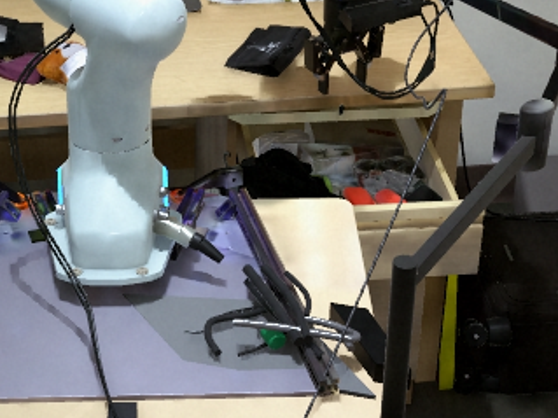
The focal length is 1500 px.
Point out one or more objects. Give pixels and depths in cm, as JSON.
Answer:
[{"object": "black pouch", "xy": [266, 42], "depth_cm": 266.5}, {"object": "yellow strip", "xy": [443, 355], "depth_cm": 302.5}]

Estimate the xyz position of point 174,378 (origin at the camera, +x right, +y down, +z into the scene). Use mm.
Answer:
(-129, 208, 1848)

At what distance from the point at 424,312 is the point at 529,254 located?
0.924 feet

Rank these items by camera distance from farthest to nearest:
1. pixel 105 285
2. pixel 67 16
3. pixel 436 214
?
pixel 436 214 > pixel 105 285 > pixel 67 16

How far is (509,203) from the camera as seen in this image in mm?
3691

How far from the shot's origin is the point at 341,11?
228.8 cm

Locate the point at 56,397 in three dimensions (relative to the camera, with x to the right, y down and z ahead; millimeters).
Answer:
(-267, 227, 1814)

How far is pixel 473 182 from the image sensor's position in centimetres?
365.5

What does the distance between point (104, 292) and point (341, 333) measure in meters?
0.343

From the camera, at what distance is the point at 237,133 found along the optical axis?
2751 millimetres

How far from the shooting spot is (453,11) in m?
3.397

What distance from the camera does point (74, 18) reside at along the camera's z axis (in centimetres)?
187.1

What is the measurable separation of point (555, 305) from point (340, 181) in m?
0.583

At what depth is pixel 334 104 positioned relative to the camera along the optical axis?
253.1cm

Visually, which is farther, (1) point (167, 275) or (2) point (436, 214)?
(2) point (436, 214)

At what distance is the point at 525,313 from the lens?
2945mm

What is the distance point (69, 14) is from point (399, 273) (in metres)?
0.562

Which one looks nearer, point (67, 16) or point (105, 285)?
point (67, 16)
